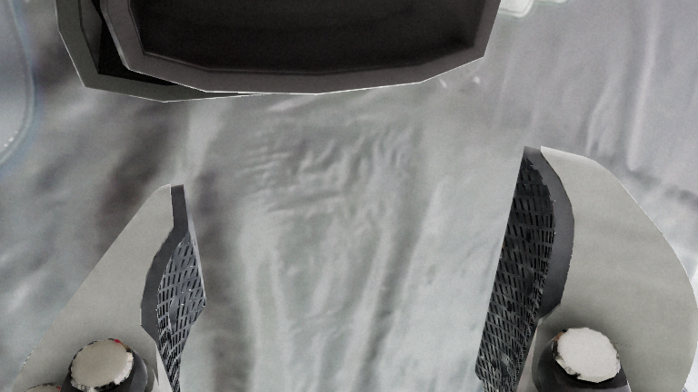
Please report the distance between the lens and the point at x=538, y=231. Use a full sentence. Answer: The distance between the lens and the point at x=538, y=231 is 3.8 inches.
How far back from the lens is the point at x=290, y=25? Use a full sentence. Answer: Relative to the camera, the point at x=290, y=25 sits at a depth of 11.7 inches.
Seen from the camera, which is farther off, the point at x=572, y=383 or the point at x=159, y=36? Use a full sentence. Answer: Of the point at x=572, y=383 and the point at x=159, y=36, the camera is farther from the point at x=159, y=36.
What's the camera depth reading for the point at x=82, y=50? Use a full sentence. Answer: The z-distance from the camera to the point at x=82, y=50 is 10.7 inches.
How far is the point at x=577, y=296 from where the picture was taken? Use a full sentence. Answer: The z-distance from the camera to the point at x=577, y=296 is 3.4 inches.
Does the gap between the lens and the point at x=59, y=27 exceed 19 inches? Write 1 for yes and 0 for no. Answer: 0
